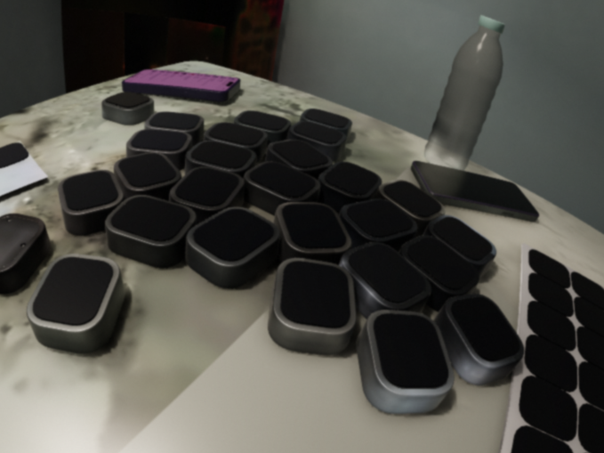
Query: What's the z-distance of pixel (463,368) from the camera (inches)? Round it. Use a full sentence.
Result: The camera depth at pixel (463,368) is 9 inches.
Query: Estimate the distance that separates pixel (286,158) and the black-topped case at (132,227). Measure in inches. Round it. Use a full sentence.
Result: The actual distance between pixel (286,158) and the black-topped case at (132,227) is close to 7 inches.
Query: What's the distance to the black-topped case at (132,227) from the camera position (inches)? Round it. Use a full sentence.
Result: The black-topped case at (132,227) appears at a camera distance of 10 inches.
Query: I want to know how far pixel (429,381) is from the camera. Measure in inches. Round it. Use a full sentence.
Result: The distance from the camera to pixel (429,381) is 8 inches.
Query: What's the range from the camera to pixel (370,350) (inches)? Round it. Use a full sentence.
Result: Pixel (370,350) appears at a camera distance of 8 inches.
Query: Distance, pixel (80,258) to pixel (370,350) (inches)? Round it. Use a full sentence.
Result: Pixel (80,258) and pixel (370,350) are 7 inches apart.
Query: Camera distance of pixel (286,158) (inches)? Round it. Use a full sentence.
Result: The z-distance from the camera to pixel (286,158) is 15 inches.
